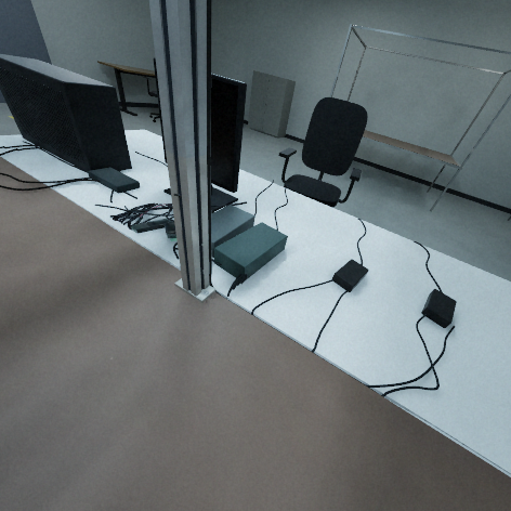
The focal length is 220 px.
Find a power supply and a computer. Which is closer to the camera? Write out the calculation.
Power supply: at (249, 258), depth ≈ 54.3 cm
Computer: at (52, 92), depth ≈ 67.7 cm
Depths: 54.3 < 67.7
Closer: power supply
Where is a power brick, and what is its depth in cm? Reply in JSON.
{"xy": [348, 279], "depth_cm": 59.4}
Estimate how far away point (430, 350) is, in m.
0.506
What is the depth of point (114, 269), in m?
0.497
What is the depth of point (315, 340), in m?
0.464
